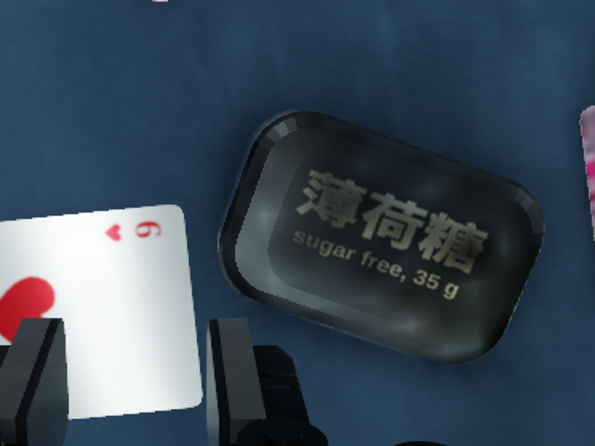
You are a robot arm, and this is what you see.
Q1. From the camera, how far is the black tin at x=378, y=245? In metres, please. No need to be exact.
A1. In camera coordinates, the black tin at x=378, y=245 has a depth of 0.23 metres.

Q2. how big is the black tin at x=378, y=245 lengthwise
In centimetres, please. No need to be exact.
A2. Measured along its longest side, the black tin at x=378, y=245 is about 7 centimetres.

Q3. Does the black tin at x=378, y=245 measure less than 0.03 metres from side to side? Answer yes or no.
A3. no

